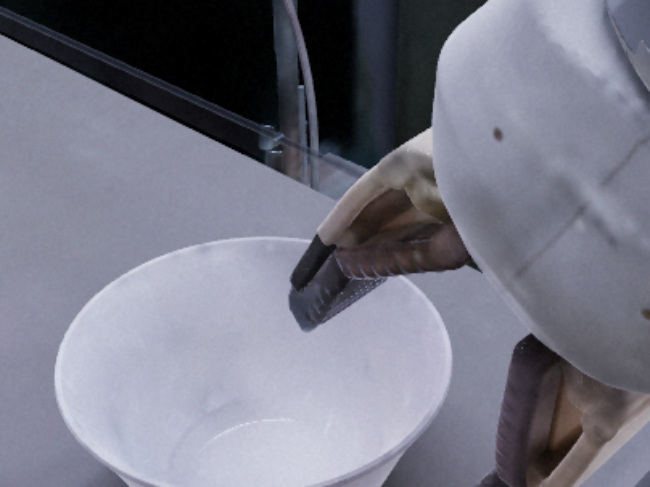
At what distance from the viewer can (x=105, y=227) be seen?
1.826ft

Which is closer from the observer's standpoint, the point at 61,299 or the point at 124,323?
the point at 124,323

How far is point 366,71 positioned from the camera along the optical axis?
1.437 m

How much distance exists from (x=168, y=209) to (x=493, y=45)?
37.1 cm

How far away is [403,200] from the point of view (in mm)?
305

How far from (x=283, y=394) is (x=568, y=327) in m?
0.228

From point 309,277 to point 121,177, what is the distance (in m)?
0.293

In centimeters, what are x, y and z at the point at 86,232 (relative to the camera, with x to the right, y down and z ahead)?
(-10.8, -0.5, 55.4)

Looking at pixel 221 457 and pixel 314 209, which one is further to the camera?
pixel 314 209

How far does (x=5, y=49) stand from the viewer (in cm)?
69.9

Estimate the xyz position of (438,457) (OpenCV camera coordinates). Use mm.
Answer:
(42, 79, 436)

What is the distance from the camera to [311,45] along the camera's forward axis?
1.340m

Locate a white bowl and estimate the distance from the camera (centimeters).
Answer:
(298, 455), 42.6 centimeters

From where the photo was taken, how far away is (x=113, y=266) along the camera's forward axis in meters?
0.533

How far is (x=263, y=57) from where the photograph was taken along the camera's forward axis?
1287mm

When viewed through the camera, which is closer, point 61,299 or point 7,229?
point 61,299

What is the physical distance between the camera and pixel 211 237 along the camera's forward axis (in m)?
0.550

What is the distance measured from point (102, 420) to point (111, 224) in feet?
0.613
